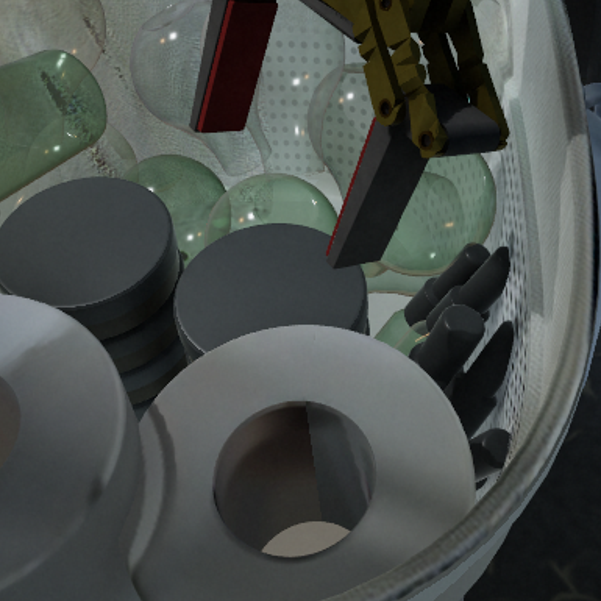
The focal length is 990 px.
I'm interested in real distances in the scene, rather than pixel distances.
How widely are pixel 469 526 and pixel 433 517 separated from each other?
5.5cm

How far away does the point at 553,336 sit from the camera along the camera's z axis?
31.5 centimetres

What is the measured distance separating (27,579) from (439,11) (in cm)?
20.7

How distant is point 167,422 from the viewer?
318mm

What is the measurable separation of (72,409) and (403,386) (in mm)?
103

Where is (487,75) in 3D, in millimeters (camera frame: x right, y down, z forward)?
(60, -72, 314)

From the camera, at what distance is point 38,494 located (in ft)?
0.91

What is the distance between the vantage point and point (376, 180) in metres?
0.33

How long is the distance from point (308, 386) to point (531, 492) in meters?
0.10

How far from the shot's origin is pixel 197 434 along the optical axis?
0.31m

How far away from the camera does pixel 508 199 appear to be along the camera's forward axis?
41.9cm

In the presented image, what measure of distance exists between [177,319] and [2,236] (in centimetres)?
9.5

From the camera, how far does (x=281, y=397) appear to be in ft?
1.05

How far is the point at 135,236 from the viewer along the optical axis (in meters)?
0.43

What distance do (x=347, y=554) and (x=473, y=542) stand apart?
0.06 meters

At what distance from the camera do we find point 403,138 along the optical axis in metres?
0.32

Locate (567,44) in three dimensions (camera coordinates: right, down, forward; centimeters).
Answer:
(9.5, -9.2, 35.1)

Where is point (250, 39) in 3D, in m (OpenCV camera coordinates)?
(-0.019, -0.101, 0.385)
